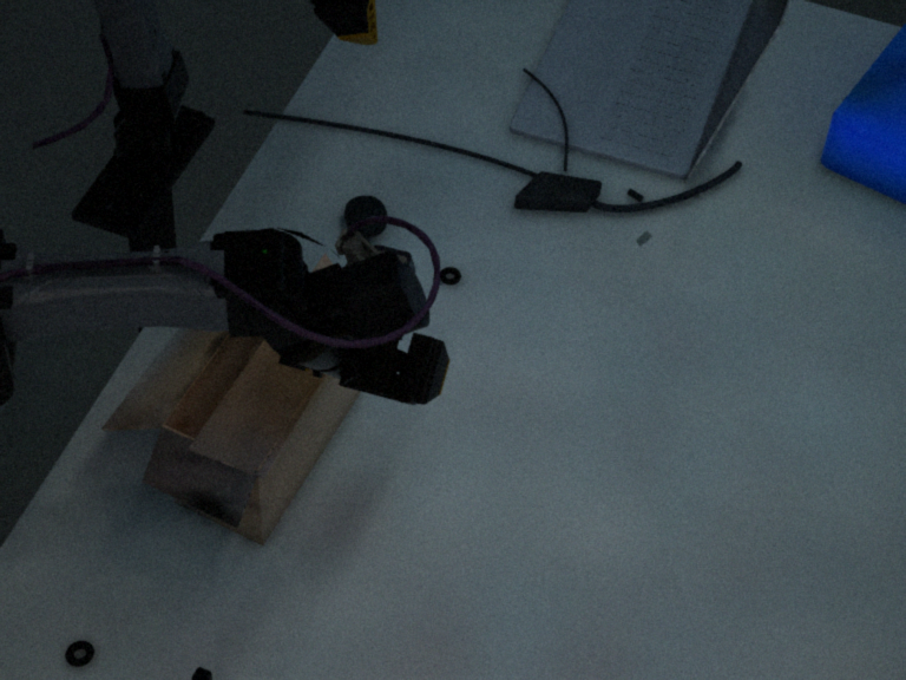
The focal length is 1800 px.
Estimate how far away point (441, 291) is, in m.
2.033
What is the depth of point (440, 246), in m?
2.078
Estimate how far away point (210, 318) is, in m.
1.458
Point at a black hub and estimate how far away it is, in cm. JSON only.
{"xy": [545, 190], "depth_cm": 211.3}
